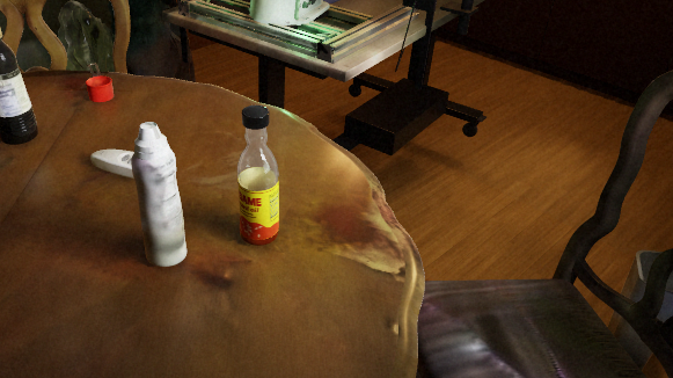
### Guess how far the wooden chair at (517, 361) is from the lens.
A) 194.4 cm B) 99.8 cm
B

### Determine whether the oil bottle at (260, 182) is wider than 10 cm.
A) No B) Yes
A

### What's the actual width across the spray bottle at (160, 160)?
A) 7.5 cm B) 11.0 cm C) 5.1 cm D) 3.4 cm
C

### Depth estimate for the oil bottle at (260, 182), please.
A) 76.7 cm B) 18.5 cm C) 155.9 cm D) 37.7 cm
A

